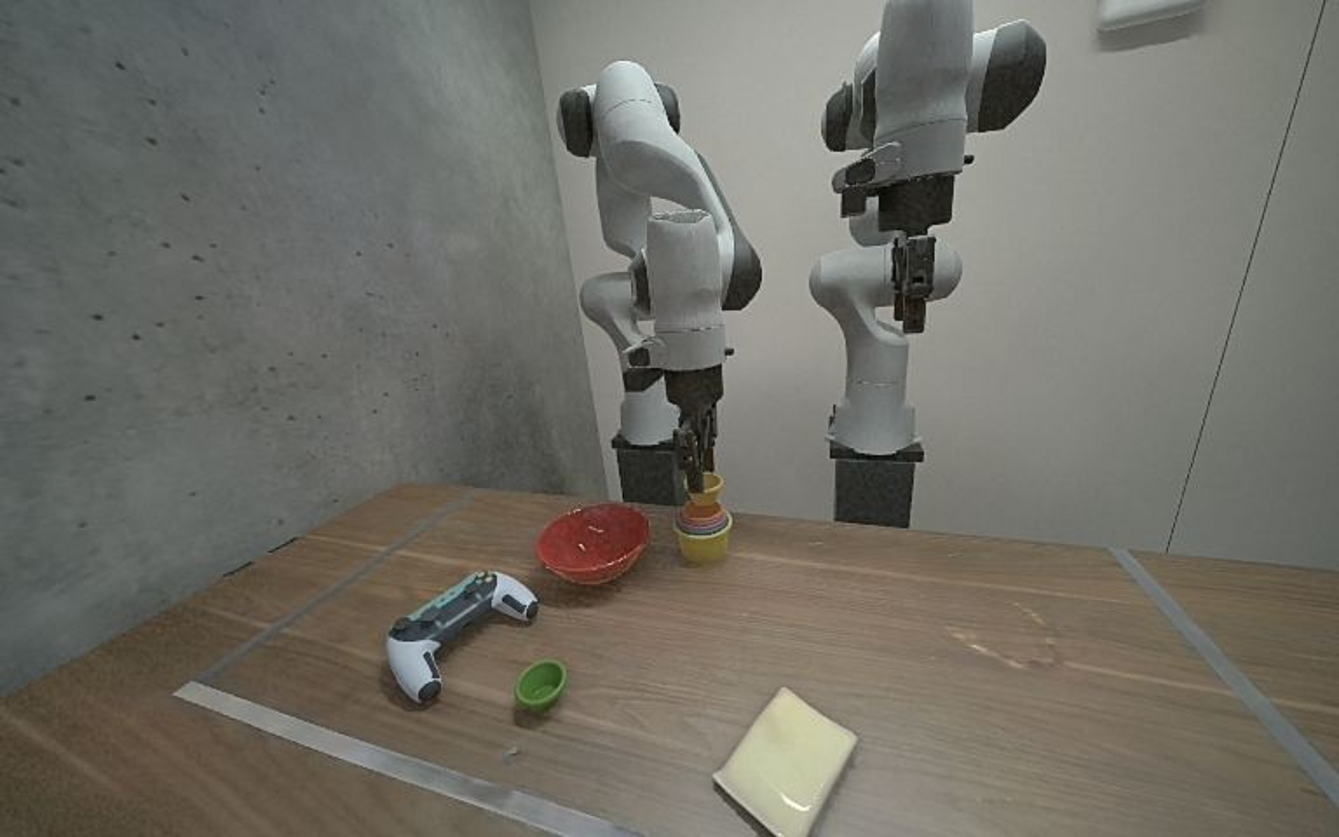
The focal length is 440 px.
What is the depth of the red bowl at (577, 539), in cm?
63.8
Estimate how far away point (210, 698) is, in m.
0.488
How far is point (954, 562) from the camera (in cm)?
58.0
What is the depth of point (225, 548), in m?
0.715
